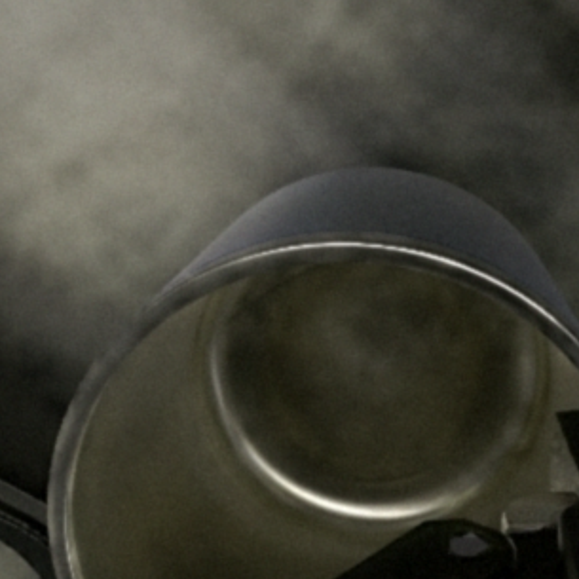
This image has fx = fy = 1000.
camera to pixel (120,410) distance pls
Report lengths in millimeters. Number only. 168
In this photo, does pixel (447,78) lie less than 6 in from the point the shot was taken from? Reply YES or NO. NO
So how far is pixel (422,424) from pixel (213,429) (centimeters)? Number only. 4.8
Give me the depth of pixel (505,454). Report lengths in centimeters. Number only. 22.3
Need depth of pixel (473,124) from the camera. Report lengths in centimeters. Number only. 23.6
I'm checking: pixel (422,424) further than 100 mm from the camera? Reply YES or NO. YES
